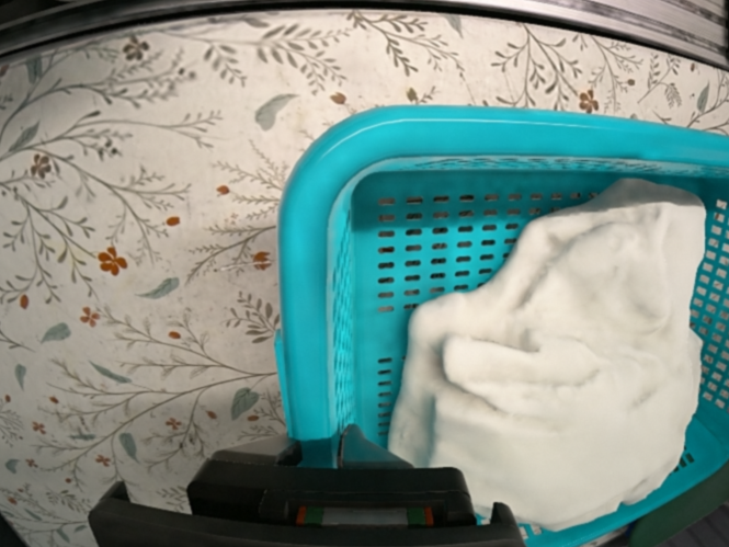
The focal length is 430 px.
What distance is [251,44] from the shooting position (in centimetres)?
21.3

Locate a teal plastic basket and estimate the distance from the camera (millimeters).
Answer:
(316, 378), 126 millimeters

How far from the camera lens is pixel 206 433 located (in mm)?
303

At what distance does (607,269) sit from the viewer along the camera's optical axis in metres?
0.206

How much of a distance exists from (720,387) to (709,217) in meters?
0.143

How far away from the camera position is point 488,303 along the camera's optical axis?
236 mm

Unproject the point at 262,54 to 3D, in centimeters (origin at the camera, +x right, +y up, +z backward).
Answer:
(-5.8, 12.3, -21.6)

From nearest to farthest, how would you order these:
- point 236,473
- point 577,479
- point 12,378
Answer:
point 236,473 < point 577,479 < point 12,378

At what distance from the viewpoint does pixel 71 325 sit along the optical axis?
0.819 ft

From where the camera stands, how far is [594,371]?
20.8 cm

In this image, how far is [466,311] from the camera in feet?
0.750

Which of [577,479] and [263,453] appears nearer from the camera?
[263,453]

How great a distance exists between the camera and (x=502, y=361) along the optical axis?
0.701 ft

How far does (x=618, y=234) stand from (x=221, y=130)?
0.752ft

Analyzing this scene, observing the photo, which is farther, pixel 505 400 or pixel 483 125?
pixel 505 400

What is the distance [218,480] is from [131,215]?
0.641ft

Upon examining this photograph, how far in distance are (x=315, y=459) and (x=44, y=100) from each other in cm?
25.0

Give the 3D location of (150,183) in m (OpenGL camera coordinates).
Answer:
(-0.127, 0.052, -0.230)
